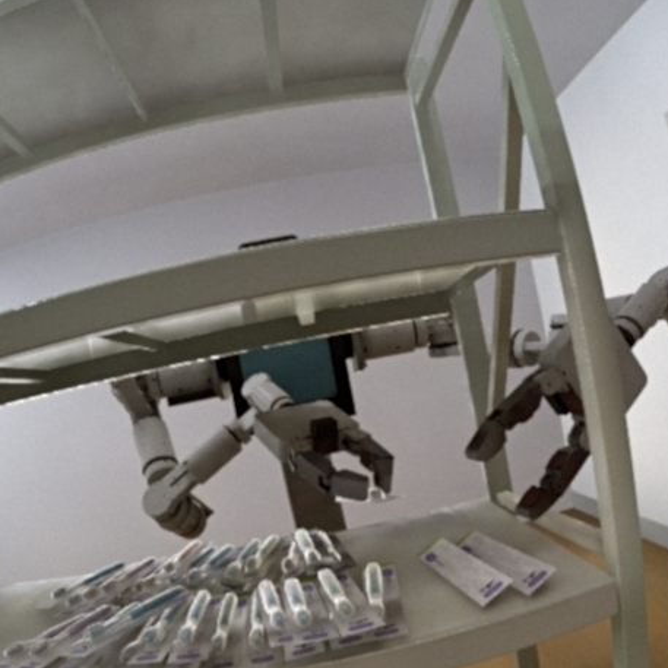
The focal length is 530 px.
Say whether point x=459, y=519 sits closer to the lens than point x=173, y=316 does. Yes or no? no
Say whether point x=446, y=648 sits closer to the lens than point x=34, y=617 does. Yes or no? yes
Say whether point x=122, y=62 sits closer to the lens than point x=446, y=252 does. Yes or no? no
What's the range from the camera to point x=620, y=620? about 0.473 m
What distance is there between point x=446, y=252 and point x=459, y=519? about 0.546 m
